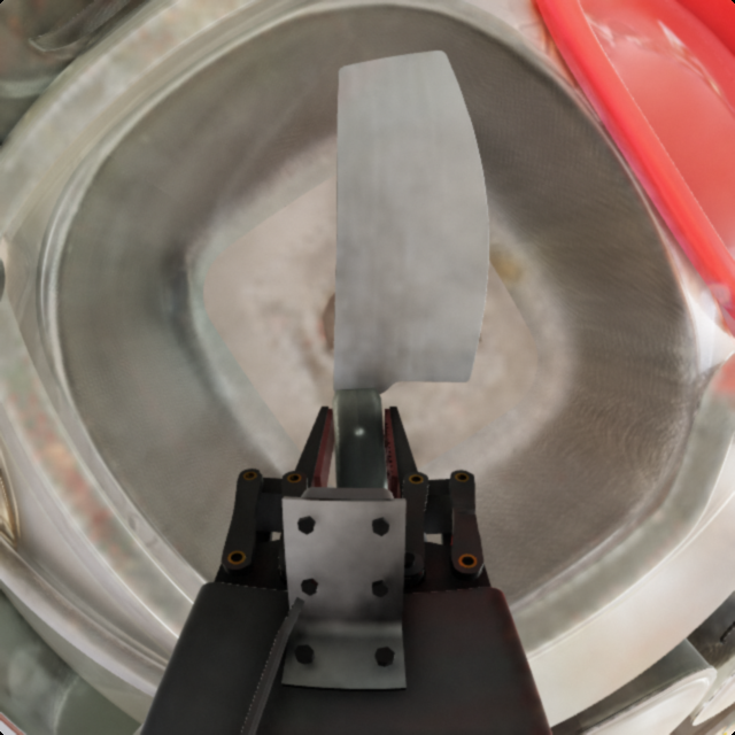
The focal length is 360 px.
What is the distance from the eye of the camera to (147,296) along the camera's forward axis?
10.03 inches

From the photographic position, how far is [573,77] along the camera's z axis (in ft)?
0.41

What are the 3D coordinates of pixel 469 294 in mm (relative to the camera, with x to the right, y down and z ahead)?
(55, -40, 186)

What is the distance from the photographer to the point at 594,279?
210 mm

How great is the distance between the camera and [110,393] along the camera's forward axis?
0.18 meters

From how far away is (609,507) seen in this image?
0.18 m

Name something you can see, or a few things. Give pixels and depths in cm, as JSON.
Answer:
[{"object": "black handled kitchen cleaver", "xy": [430, 182], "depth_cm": 16.1}]

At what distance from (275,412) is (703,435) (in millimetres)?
325

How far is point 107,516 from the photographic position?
0.15 m

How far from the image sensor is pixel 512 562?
19.1cm

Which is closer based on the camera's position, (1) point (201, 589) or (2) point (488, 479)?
(1) point (201, 589)

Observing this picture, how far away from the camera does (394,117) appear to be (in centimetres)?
14.7

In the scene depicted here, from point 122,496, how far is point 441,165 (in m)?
0.25

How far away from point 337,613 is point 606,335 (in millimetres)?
259

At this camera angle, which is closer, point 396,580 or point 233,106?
point 396,580

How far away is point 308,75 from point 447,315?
0.18 metres

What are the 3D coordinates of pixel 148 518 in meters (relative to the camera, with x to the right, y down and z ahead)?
(-0.121, 0.084, 0.159)

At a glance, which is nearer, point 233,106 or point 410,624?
point 410,624
